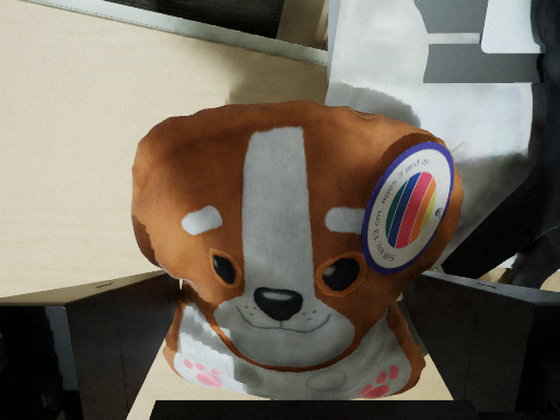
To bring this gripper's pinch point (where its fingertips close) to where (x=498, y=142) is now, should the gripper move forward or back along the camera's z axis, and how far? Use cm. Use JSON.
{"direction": "forward", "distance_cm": 5.1}

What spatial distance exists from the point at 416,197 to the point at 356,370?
6.5cm

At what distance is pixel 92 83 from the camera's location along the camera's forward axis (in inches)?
10.57

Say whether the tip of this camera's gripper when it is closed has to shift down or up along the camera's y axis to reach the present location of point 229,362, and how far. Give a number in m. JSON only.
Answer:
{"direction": "down", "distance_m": 0.027}

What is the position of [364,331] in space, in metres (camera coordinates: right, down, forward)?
(0.027, 0.039, 0.152)

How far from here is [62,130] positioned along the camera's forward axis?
27.9 cm

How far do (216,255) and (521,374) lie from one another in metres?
0.079

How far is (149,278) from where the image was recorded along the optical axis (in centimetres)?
14.0

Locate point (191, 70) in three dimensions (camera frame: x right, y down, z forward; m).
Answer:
(-0.050, -0.080, 0.274)

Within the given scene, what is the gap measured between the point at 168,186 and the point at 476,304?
8.6 cm

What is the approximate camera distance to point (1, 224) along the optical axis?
30.3 centimetres

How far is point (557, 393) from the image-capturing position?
9.5 cm

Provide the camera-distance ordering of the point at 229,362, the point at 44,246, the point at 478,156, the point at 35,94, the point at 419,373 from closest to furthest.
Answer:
the point at 229,362 < the point at 419,373 < the point at 478,156 < the point at 35,94 < the point at 44,246

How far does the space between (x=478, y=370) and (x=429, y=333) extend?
0.091 ft

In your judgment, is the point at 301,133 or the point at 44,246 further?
the point at 44,246

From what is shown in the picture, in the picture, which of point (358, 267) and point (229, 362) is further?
point (229, 362)

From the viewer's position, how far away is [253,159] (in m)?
0.123

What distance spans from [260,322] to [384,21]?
0.432ft

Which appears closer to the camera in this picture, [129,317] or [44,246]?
[129,317]

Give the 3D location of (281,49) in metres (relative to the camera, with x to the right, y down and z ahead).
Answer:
(0.001, -0.093, 0.279)

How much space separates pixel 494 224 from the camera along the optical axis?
22.5 centimetres

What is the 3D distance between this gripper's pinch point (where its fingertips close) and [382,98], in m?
0.090

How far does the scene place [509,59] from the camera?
7.77 inches

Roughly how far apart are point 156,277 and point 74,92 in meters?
0.170

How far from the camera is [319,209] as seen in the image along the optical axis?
124mm

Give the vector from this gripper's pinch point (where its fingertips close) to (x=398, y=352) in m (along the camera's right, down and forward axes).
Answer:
(0.038, 0.028, 0.003)

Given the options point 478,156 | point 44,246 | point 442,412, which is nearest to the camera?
point 442,412
